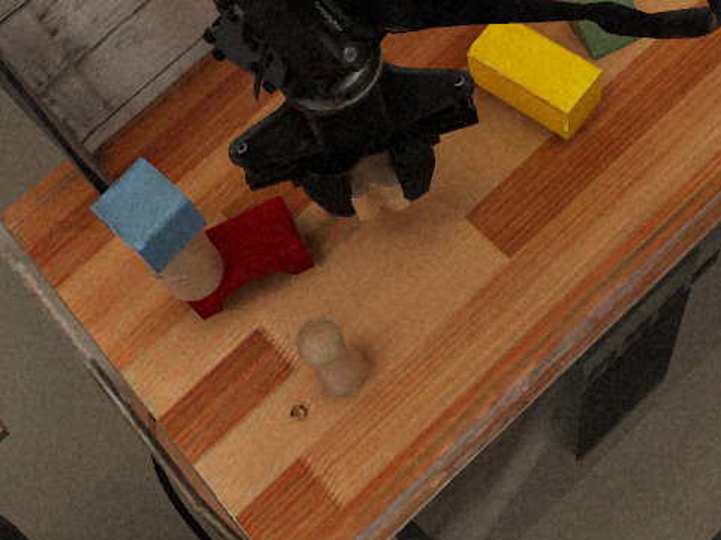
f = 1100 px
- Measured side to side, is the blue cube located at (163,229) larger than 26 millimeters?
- Yes.
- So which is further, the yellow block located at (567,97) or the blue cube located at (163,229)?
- Of the two, the yellow block located at (567,97) and the blue cube located at (163,229), the farther is the yellow block.
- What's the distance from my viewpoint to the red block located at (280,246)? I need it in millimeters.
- The distance between the lens and the red block located at (280,246) is 512 millimeters.
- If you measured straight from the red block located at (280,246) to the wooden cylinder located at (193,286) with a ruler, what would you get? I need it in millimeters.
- The real-world distance between the red block located at (280,246) and the wooden cylinder located at (193,286) is approximately 46 millimeters.
